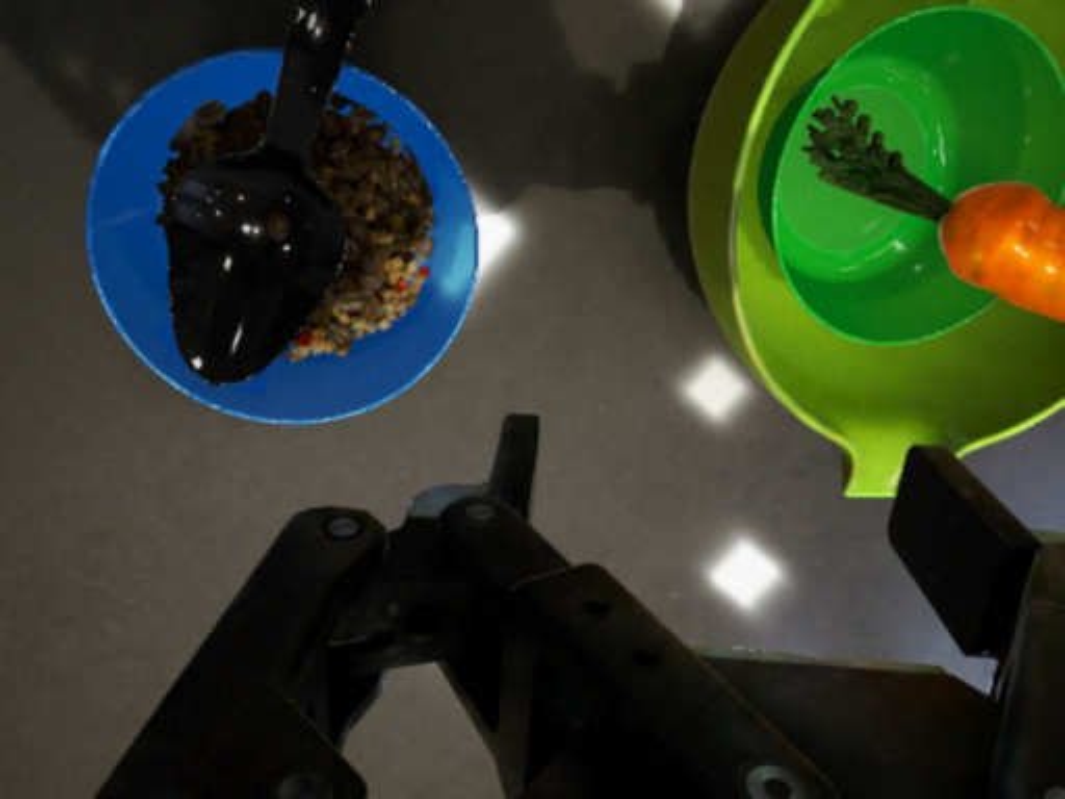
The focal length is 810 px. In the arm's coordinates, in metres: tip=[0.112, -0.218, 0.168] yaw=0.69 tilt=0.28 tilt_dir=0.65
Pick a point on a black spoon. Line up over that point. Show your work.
Black spoon: pixel (256, 281)
Going straight down, the gripper lands at: (523, 255)
Offset right in the image ≈ -0.099 m
Offset up in the image ≈ -0.004 m
Image right, in the arm's axes = (cos(yaw), sin(yaw)) = (cos(0.69), sin(0.69)) = (0.771, 0.637)
Image up, in the arm's axes = (-sin(yaw), cos(yaw)) = (-0.637, 0.771)
Move = offset right * image right + offset up * image up = -0.099 * (0.771, 0.637) + (-0.004) * (-0.637, 0.771) = (-0.074, -0.066) m
Target = tip + move = (0.112, -0.218) + (-0.074, -0.066) = (0.038, -0.284) m
Distance to move = sqrt((-0.074)^2 + (-0.066)^2) = 0.099 m
Lined up to begin with (within 0.02 m)? 0.099 >= 0.02, so no
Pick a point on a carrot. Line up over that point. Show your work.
Carrot: pixel (1028, 261)
Going straight down, the gripper lands at: (523, 255)
Offset right in the image ≈ 0.162 m
Offset up in the image ≈ 0.018 m
Image right, in the arm's axes = (cos(yaw), sin(yaw)) = (cos(0.69), sin(0.69)) = (0.771, 0.637)
Image up, in the arm's axes = (-sin(yaw), cos(yaw)) = (-0.637, 0.771)
Move = offset right * image right + offset up * image up = 0.162 * (0.771, 0.637) + 0.018 * (-0.637, 0.771) = (0.113, 0.117) m
Target = tip + move = (0.112, -0.218) + (0.113, 0.117) = (0.225, -0.101) m
Distance to move = sqrt(0.113^2 + 0.117^2) = 0.163 m
Lined up to begin with (within 0.02 m)? 0.163 >= 0.02, so no
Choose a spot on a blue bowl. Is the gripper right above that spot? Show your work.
Blue bowl: pixel (119, 186)
Going straight down, the gripper lands at: (523, 255)
Offset right in the image ≈ -0.138 m
Offset up in the image ≈ 0.028 m
Image right, in the arm's axes = (cos(yaw), sin(yaw)) = (cos(0.69), sin(0.69)) = (0.771, 0.637)
Image up, in the arm's axes = (-sin(yaw), cos(yaw)) = (-0.637, 0.771)
Move = offset right * image right + offset up * image up = -0.138 * (0.771, 0.637) + 0.028 * (-0.637, 0.771) = (-0.124, -0.066) m
Target = tip + move = (0.112, -0.218) + (-0.124, -0.066) = (-0.012, -0.284) m
Distance to move = sqrt((-0.124)^2 + (-0.066)^2) = 0.140 m
Lined up (within 0.02 m)? 0.140 >= 0.02, so no
